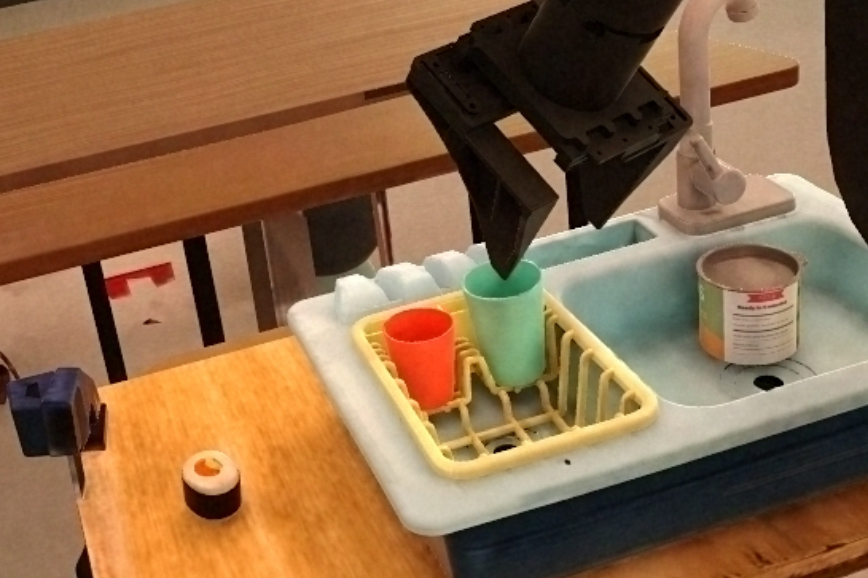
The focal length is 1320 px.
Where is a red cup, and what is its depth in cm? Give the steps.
Pixel: (427, 355)
Endpoints: (390, 359), (453, 359)
Size in the image = 453 − 390 = 63 px
True size ≈ 3.8 cm
Depth = focal length × true size ÷ size in the image = 1320 × 3.8 ÷ 63 = 79.6 cm
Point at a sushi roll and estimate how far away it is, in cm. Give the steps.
Pixel: (212, 470)
Endpoints: (209, 450), (214, 521)
Size in the image = √((214 − 209)² + (521 − 450)²) = 71 px
True size ≈ 4.4 cm
Depth = focal length × true size ÷ size in the image = 1320 × 4.4 ÷ 71 = 81.8 cm
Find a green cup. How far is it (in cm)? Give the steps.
Pixel: (515, 333)
Endpoints: (471, 324), (544, 322)
Size in the image = √((544 − 471)² + (324 − 322)²) = 73 px
True size ≈ 4.5 cm
Depth = focal length × true size ÷ size in the image = 1320 × 4.5 ÷ 73 = 81.4 cm
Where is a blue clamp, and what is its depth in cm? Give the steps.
Pixel: (66, 410)
Endpoints: (49, 372), (82, 498)
Size in the image = √((82 − 49)² + (498 − 372)²) = 130 px
True size ≈ 8.6 cm
Depth = focal length × true size ÷ size in the image = 1320 × 8.6 ÷ 130 = 87.3 cm
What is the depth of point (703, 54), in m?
0.87
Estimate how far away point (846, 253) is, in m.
0.89
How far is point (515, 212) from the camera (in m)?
0.68
